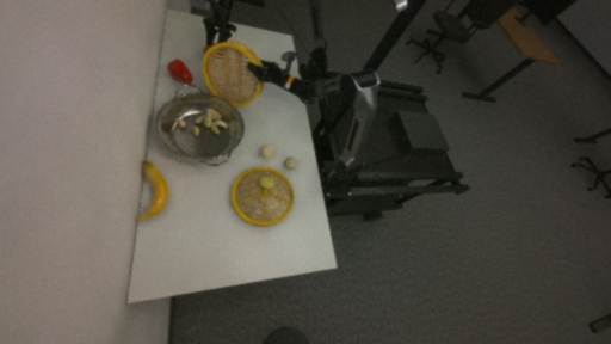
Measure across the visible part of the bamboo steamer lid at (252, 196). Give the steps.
True size ≈ 21.6 cm
Edge pixels: (230, 196), (293, 196)
Size in pixels = 293 - 230 = 63 px
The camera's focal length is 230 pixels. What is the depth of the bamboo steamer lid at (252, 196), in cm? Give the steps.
Distance from the camera = focal length · true size / size in pixels = 230 · 21.6 / 63 = 78.9 cm
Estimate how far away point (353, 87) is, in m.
0.60
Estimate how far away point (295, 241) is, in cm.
78.6
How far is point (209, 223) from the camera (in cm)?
72.3
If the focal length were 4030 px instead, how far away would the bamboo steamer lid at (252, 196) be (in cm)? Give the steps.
Distance from the camera = focal length · true size / size in pixels = 4030 · 21.6 / 63 = 1381.7 cm
